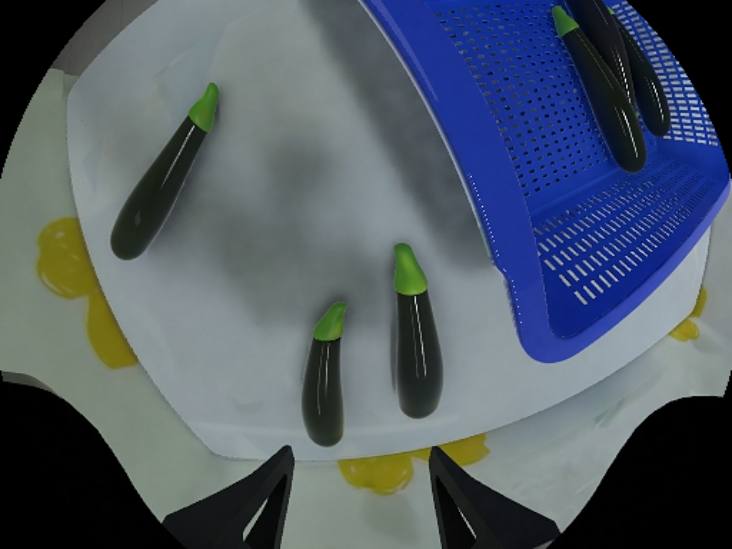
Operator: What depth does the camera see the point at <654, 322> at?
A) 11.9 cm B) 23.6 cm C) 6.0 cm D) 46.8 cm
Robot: B)
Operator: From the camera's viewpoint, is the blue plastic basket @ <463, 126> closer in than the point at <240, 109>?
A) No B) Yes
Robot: B)
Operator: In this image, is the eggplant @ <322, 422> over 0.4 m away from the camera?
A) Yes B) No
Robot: B)
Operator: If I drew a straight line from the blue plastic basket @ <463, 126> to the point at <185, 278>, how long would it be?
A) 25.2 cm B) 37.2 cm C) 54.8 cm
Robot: A)
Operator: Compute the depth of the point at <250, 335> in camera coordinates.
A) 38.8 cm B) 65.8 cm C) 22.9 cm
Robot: C)
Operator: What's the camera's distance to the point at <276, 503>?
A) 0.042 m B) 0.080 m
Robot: B)
